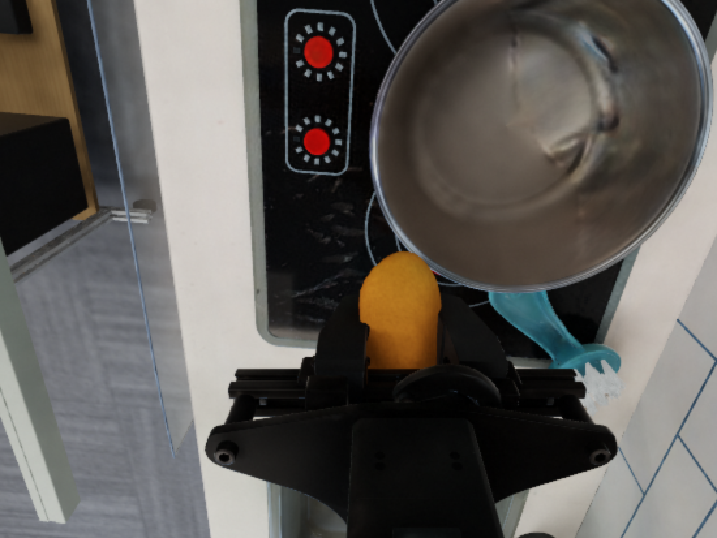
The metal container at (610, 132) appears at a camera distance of 197 mm.
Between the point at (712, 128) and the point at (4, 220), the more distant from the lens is the point at (4, 220).
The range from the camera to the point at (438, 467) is 96 mm.
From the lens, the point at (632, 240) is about 176 mm away.
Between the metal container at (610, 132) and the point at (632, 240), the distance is 53 mm.
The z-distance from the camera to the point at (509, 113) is 201 mm.
